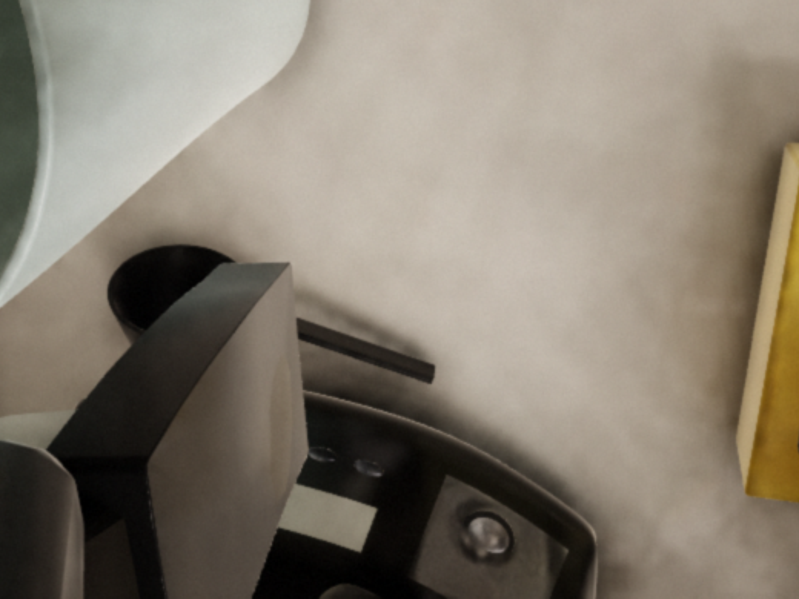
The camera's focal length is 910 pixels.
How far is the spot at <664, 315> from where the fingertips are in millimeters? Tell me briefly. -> 148 mm in a straight line.
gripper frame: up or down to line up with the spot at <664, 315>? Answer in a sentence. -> Move down.
